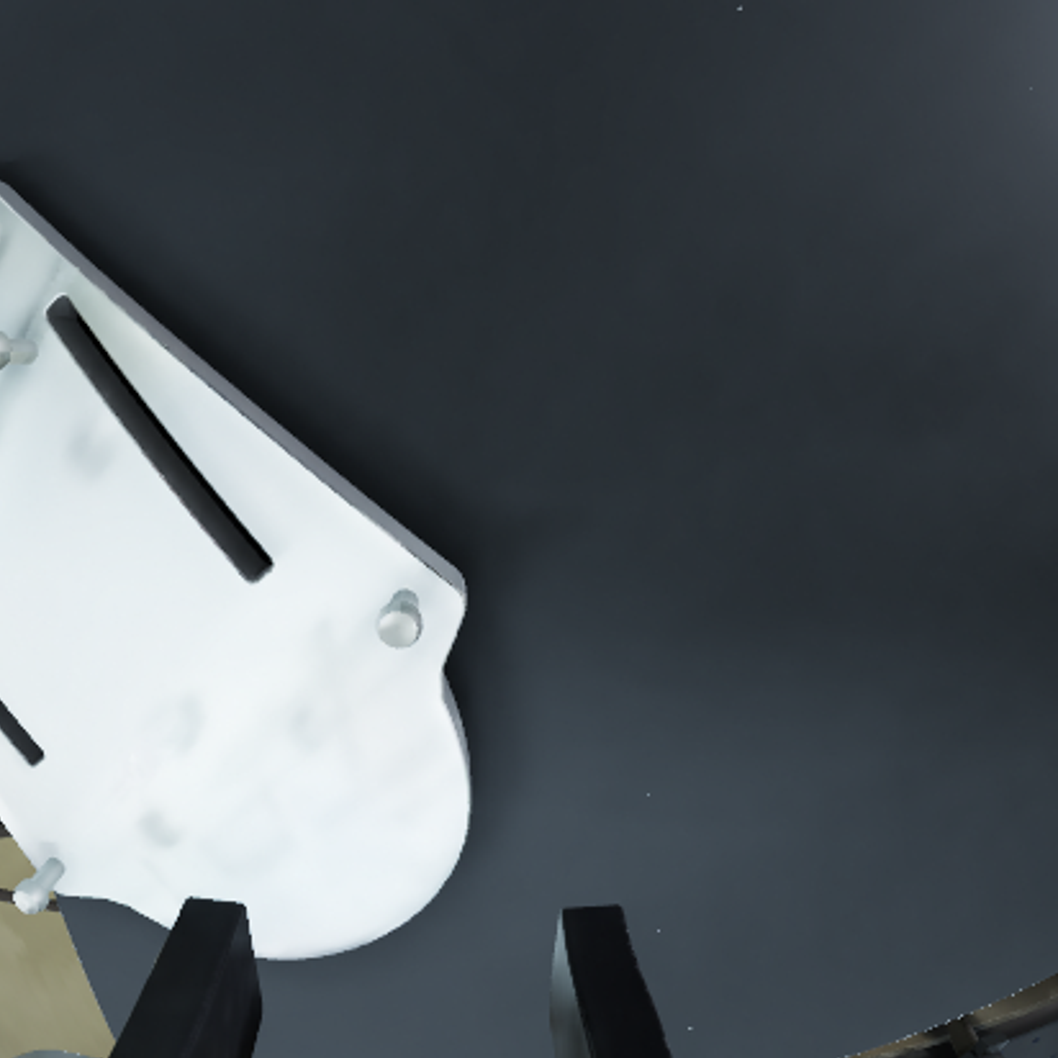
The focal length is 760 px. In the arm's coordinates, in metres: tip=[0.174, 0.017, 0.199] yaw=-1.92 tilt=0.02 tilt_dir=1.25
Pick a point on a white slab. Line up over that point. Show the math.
White slab: pixel (216, 735)
Spot straight below the gripper: (437, 644)
Error right in the picture ≈ -0.065 m
Error up in the picture ≈ -0.032 m
Picture right, in the arm's axes = (cos(yaw), sin(yaw)) = (cos(-1.92), sin(-1.92)) = (-0.342, -0.940)
Picture up, in the arm's axes = (-sin(yaw), cos(yaw)) = (0.940, -0.342)
Move = error right · picture right + error up · picture up = -0.065 · (-0.342, -0.940) + (-0.032) · (0.940, -0.342) = (-0.008, 0.072) m
Target = tip + move = (0.174, 0.017) + (-0.008, 0.072) = (0.166, 0.089) m
Length of the move = √((-0.008)² + 0.072²) = 0.072 m
Lined up before moving (within 0.02 m)? 0.072 ≥ 0.02, so no
